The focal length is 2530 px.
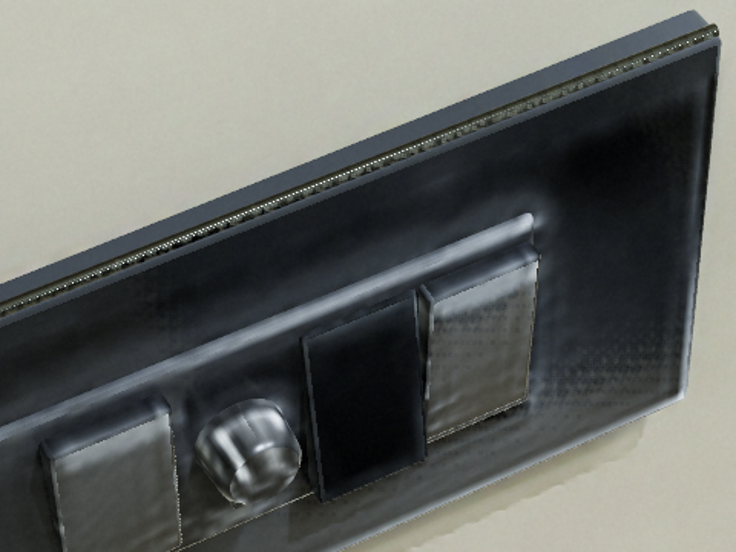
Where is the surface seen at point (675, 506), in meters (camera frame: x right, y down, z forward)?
(0.068, 0.051, 0.557)

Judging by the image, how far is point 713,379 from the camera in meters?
0.531

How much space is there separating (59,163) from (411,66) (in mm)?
64

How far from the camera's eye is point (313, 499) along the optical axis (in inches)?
18.65

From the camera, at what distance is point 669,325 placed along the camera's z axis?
0.493m

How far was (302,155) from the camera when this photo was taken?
1.386ft

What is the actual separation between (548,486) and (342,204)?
0.124 meters

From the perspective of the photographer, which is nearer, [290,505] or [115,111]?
[115,111]

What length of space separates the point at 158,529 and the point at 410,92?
0.302 ft

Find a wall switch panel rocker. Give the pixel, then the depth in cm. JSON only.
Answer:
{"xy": [367, 396], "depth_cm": 45.4}

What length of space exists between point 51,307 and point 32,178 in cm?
2.3

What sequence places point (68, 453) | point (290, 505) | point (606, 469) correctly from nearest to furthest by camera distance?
point (68, 453), point (290, 505), point (606, 469)

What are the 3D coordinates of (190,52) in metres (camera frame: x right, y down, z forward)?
(-0.028, -0.035, 0.394)

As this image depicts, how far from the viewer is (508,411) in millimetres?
486

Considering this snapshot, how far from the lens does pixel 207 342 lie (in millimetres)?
429

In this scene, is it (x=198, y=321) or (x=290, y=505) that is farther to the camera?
(x=290, y=505)

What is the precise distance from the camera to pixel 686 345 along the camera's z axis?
0.501m

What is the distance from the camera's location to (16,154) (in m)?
0.390
